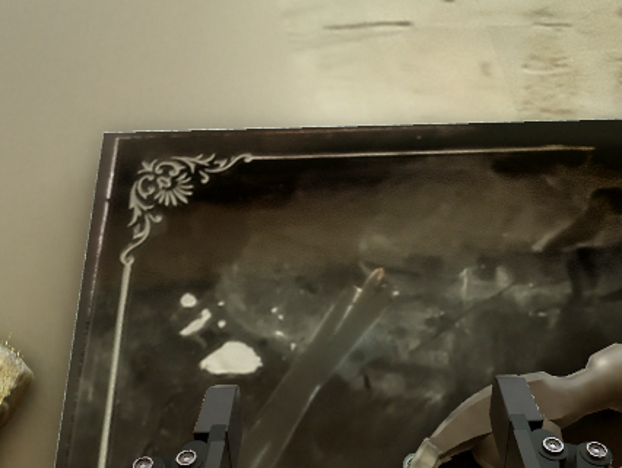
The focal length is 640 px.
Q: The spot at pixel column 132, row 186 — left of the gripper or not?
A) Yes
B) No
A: A) Yes
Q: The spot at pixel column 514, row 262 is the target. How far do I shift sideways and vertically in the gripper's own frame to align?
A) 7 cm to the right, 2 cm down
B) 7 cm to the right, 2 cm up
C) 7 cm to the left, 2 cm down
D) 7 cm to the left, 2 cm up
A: A) 7 cm to the right, 2 cm down
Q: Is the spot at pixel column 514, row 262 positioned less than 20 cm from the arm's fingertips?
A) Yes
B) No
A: A) Yes
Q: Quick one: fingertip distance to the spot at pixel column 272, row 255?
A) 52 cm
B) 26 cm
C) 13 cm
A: C) 13 cm
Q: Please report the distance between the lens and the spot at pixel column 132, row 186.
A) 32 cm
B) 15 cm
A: A) 32 cm
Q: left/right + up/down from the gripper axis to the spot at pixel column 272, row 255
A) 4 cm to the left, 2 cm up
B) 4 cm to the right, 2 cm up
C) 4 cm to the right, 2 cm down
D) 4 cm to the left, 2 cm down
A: D) 4 cm to the left, 2 cm down
